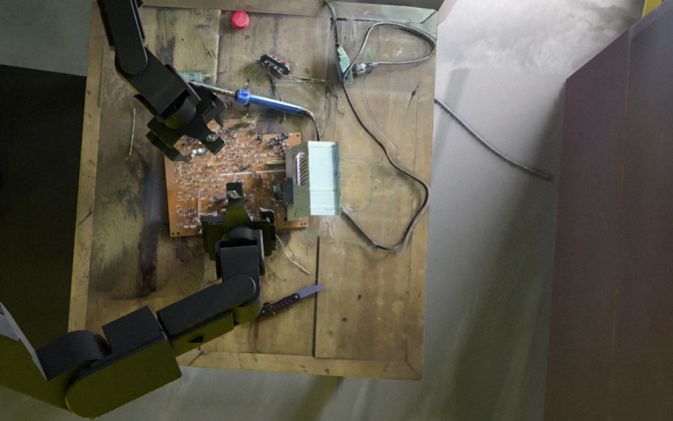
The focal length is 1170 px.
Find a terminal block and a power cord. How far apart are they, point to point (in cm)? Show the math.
Terminal block: pixel (281, 68), depth: about 206.6 cm
Power cord: pixel (373, 243), depth: about 205.1 cm
Difference in the image plane: about 34.8 cm
Depth difference = 206.6 - 205.1 = 1.5 cm
Total distance = sqrt(difference in the image plane^2 + depth difference^2) = sqrt(34.8^2 + 1.5^2) = 34.8 cm
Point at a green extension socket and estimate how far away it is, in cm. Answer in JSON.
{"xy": [343, 60], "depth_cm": 205.5}
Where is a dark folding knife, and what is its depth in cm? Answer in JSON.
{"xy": [269, 308], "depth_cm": 202.5}
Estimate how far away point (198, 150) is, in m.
2.036
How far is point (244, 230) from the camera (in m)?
1.849
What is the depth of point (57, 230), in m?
2.545
